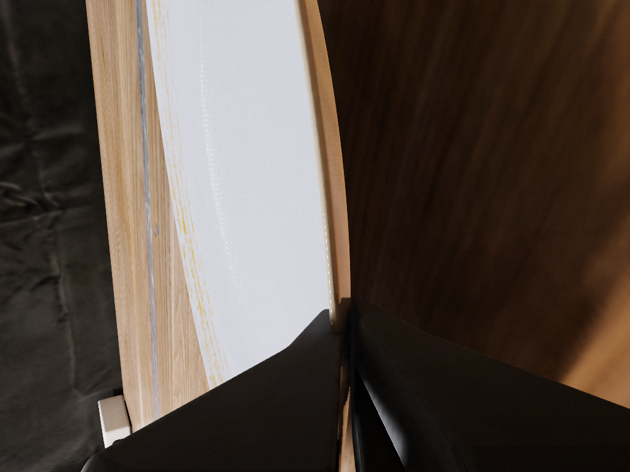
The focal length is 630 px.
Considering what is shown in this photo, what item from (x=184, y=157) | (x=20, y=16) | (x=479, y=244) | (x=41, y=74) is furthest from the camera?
(x=41, y=74)

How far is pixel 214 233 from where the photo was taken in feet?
0.951

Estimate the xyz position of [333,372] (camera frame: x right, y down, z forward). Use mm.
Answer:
(2, 16, 73)

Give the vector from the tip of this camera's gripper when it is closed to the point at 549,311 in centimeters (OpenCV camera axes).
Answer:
(4.3, -0.3, 1.0)

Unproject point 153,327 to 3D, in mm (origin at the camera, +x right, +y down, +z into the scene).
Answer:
(-169, 96, 660)

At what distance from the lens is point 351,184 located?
0.201 m

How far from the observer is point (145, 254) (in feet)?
2.029

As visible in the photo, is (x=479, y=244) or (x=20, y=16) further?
(x=20, y=16)

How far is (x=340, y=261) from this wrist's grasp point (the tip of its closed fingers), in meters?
0.028

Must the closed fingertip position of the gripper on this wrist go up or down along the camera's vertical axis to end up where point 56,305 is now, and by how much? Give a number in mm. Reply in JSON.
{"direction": "down", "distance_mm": 87}

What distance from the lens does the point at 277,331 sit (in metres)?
0.204

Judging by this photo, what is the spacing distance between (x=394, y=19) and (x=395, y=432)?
123 millimetres

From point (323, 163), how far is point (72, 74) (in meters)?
0.717

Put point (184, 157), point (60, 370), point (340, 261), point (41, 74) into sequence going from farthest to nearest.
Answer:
point (60, 370) → point (41, 74) → point (184, 157) → point (340, 261)

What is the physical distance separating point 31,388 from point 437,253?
41.48 inches

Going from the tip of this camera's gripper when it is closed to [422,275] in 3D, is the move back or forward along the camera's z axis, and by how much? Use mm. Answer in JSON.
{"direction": "forward", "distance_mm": 51}

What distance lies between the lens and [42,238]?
0.853 meters

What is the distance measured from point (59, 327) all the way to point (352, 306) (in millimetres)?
974

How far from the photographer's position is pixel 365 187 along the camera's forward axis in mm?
194

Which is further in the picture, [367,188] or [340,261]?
[367,188]

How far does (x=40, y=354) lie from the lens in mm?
1004

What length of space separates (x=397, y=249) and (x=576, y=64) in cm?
8.1

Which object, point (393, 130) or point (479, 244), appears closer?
point (479, 244)

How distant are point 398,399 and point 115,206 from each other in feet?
2.446

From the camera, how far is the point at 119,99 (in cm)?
58.7

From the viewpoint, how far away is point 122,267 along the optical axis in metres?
0.817

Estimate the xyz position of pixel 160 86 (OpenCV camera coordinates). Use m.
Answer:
(-0.078, -0.076, 0.320)
